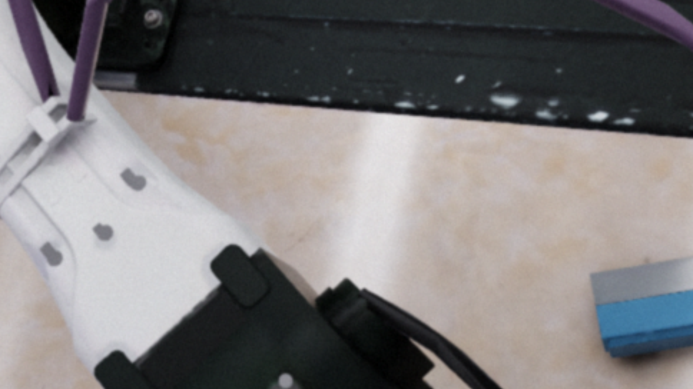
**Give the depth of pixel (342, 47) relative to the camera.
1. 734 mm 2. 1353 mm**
1

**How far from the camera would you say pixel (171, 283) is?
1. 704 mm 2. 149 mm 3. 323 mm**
3

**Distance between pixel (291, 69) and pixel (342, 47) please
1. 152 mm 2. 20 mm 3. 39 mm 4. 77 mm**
3

